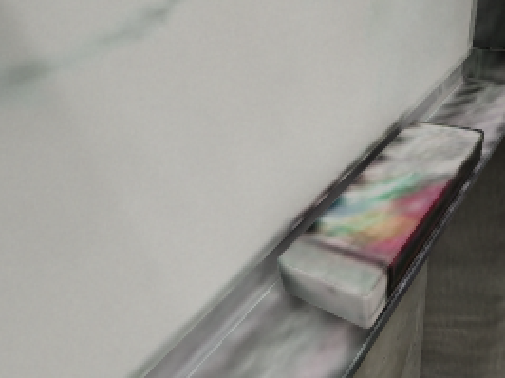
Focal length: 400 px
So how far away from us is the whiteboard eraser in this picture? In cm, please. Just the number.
20.0

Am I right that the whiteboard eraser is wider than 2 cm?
Yes.

